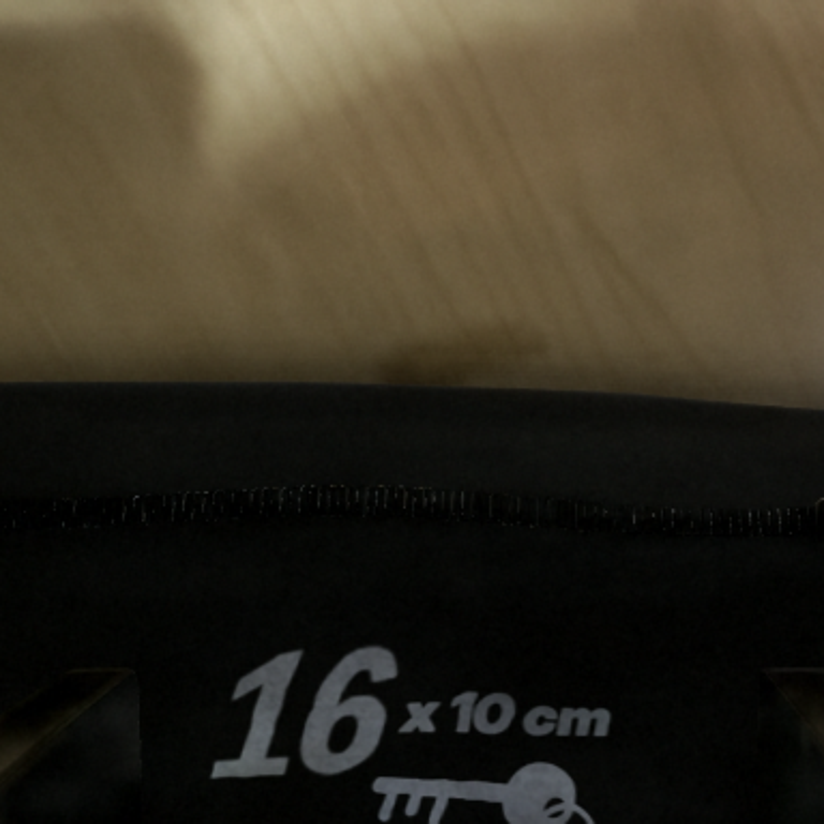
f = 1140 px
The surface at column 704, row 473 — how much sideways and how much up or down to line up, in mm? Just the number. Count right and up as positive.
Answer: (34, 29)
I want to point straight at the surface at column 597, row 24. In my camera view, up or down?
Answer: up
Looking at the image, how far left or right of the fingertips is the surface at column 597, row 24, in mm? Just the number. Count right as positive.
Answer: 21
